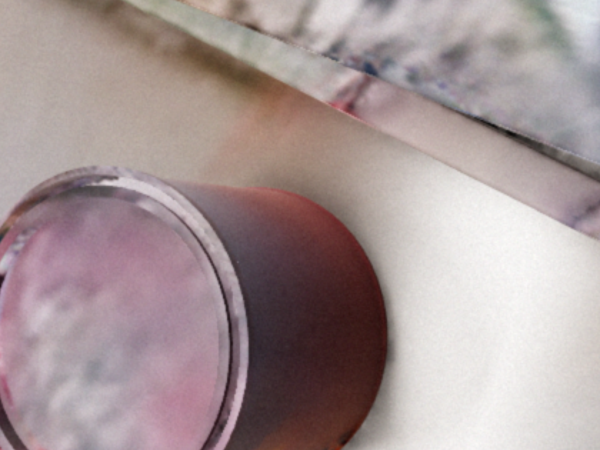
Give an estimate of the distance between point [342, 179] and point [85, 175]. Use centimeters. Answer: 9.0 cm.
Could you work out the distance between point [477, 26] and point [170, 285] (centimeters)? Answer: 10.1 cm.
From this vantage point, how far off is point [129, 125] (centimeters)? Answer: 42.4 cm.
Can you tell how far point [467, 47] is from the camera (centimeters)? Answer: 31.9 cm.
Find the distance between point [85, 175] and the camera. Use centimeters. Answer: 32.7 cm.
